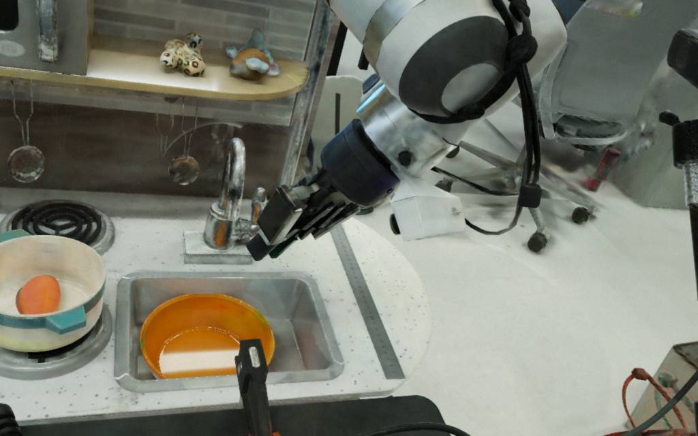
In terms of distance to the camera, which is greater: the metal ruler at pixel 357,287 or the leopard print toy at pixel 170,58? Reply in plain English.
The metal ruler is the more distant one.

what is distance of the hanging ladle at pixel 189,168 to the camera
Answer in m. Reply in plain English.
0.798 meters, roughly.

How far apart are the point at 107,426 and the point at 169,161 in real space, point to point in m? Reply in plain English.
Straight line: 0.511 meters.

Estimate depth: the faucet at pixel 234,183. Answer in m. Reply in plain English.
The depth is 0.644 meters.

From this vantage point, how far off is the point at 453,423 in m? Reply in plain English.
It's about 1.393 meters away.

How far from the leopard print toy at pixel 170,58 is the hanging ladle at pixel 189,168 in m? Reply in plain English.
Straight line: 0.198 meters.

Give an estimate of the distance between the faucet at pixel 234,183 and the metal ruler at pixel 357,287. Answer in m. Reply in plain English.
My estimate is 0.256 meters.

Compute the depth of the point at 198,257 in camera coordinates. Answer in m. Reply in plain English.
Estimated at 0.765 meters.

